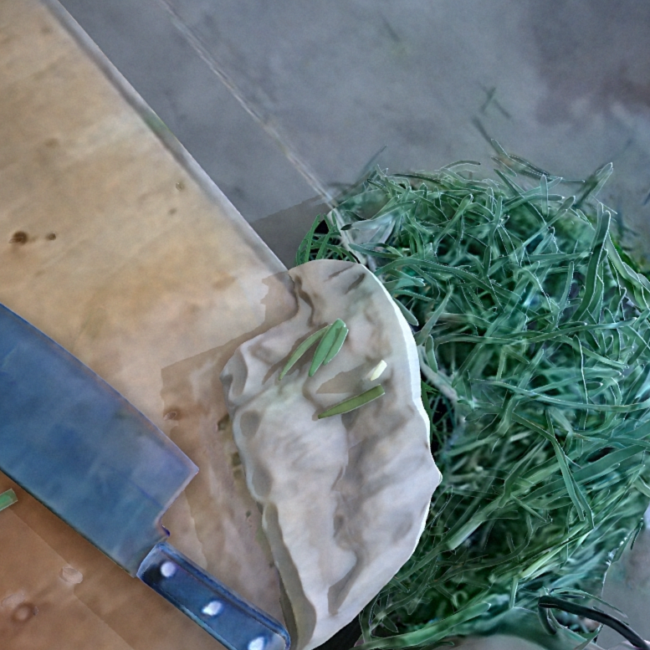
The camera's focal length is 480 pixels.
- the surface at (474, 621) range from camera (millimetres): 487
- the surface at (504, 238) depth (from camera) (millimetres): 561
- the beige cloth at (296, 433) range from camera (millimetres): 285
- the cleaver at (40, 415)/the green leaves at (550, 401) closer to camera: cleaver
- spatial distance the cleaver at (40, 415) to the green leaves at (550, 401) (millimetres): 430
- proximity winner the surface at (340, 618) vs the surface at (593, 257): surface at (340, 618)
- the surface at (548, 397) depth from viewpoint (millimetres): 473
